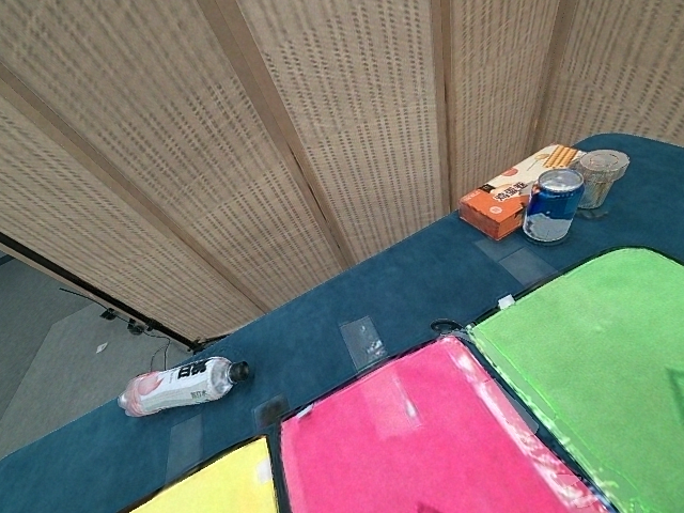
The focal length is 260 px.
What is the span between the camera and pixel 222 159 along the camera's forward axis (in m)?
0.715

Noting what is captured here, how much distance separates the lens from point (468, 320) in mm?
374

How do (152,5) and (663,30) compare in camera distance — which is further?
(663,30)

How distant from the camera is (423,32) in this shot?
717 mm

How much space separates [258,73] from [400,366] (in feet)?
2.093

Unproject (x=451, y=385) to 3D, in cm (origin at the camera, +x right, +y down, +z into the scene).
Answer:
(14.2, 16.6, 32.6)

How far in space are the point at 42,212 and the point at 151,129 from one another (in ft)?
1.560

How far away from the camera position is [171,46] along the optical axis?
536mm

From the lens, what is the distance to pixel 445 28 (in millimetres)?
740

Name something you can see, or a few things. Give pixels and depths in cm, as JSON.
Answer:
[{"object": "plastic bottle", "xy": [161, 394], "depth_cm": 40.5}]

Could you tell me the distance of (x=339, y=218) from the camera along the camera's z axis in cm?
88.3

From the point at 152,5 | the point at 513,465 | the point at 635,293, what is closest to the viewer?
the point at 513,465

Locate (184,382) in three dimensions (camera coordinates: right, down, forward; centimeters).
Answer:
(-23.3, 18.9, 39.8)

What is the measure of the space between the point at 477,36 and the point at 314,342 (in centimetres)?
99.7

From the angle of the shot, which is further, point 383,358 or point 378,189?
point 378,189

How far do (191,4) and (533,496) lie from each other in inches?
34.02

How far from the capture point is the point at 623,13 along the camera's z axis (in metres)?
0.682

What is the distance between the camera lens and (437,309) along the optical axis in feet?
1.314
